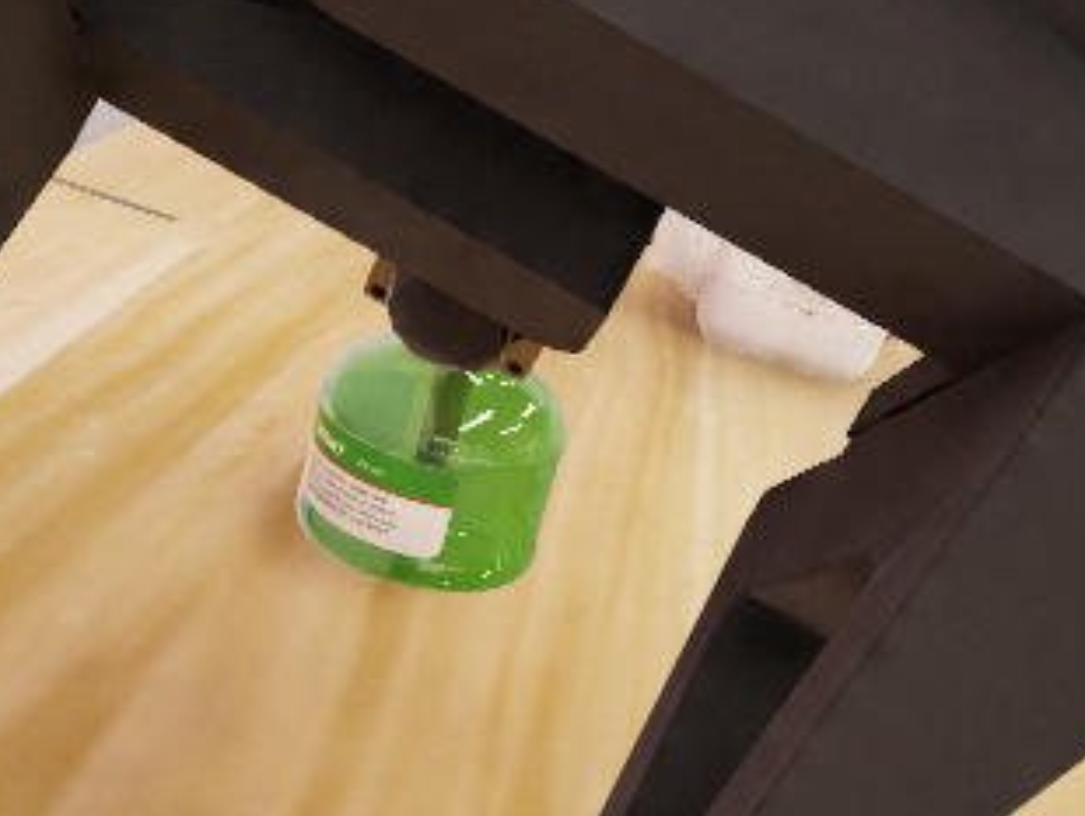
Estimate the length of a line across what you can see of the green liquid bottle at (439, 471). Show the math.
Actual size ≈ 4.5 cm
Opposite edges: (311, 436), (548, 501)
Size in the image = √((548 − 311)² + (501 − 436)²) = 246 px
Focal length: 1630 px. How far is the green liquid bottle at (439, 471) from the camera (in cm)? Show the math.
Depth = focal length × actual size / size in the image = 1630 × 4.5 / 246 = 29.8 cm
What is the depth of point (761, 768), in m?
0.103
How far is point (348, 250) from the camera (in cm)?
48.0
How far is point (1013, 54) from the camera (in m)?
0.099
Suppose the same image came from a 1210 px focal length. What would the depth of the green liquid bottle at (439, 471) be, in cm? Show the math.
Depth = focal length × actual size / size in the image = 1210 × 4.5 / 246 = 22.1 cm
